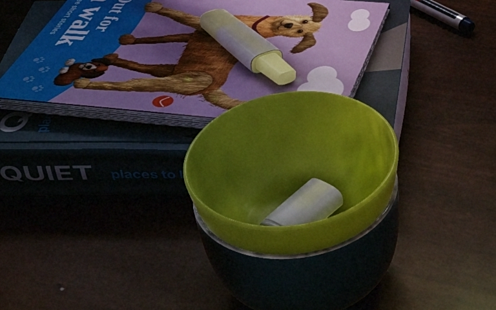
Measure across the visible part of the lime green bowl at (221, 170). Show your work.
Actual size ~ 11.3 cm
Edges: (183, 172), (396, 172)
Apparent size = 396 - 183 = 213 px
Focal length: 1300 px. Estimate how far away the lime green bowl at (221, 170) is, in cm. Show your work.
Depth = focal length * actual size / apparent size = 1300 * 11.3 / 213 = 69.0 cm
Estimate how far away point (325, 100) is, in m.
0.72
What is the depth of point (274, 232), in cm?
63.9
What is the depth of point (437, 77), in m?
0.87
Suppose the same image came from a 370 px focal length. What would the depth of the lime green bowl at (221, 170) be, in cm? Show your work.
Depth = focal length * actual size / apparent size = 370 * 11.3 / 213 = 19.6 cm
